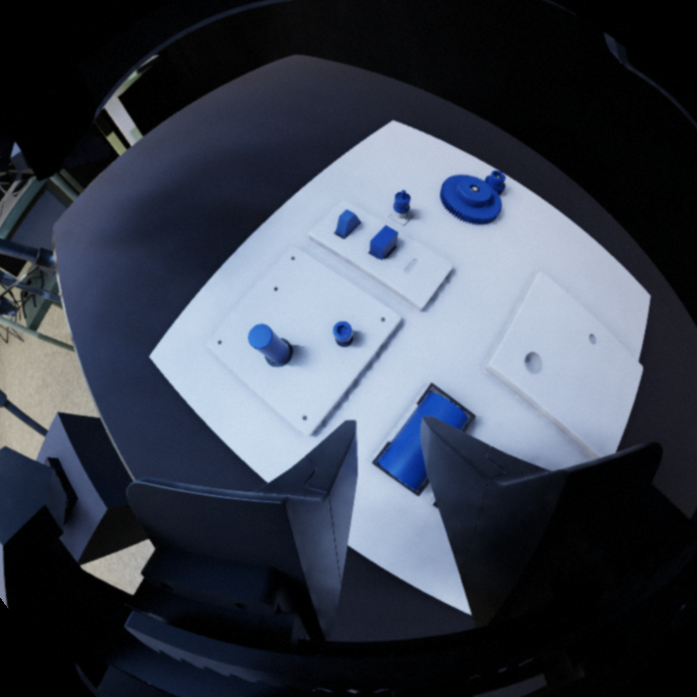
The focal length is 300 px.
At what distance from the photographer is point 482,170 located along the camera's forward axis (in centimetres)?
26.6

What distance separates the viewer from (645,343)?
8.26 inches

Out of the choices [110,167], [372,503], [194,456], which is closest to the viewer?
[372,503]

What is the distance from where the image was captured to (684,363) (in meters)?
0.20

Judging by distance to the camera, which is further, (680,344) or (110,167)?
(110,167)

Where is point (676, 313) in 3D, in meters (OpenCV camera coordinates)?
(0.429, -0.047, 0.215)

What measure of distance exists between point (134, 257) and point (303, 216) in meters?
0.20

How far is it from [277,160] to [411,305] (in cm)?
23.6

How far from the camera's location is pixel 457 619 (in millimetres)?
162

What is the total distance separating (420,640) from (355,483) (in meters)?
0.06

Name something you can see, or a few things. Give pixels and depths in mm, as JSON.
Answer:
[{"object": "blue rectangular block", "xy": [384, 236], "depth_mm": 217}, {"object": "blue cylindrical peg", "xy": [265, 342], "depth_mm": 174}]

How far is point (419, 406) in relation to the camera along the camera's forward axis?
191mm

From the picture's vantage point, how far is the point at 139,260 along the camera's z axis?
26.8cm

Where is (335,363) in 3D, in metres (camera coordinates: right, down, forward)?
(-0.009, 0.010, 0.209)

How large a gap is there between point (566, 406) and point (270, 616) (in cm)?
23.7

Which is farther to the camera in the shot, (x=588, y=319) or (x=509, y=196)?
(x=509, y=196)

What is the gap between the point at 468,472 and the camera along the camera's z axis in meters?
0.06

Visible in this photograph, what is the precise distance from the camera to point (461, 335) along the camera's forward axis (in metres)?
0.22
